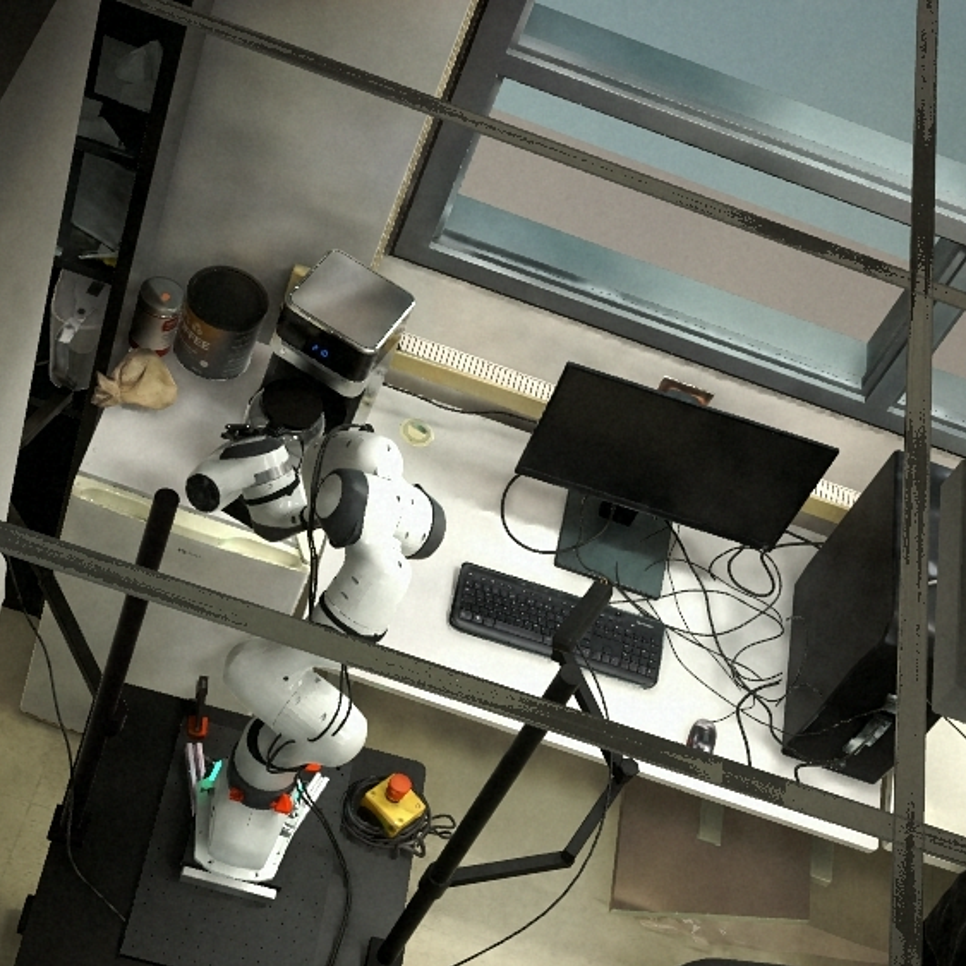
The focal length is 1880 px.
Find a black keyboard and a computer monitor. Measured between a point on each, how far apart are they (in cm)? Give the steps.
Black keyboard: pixel (505, 616), depth ~ 381.4 cm
Computer monitor: pixel (743, 498), depth ~ 380.9 cm
Difference in the image plane ~ 53.9 cm
Depth difference = 381.4 - 380.9 = 0.5 cm
Total distance = sqrt(difference in the image plane**2 + depth difference**2) = sqrt(53.9**2 + 0.5**2) = 53.9 cm
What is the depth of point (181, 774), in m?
3.234
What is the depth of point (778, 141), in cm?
351.4
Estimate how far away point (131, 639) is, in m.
2.655
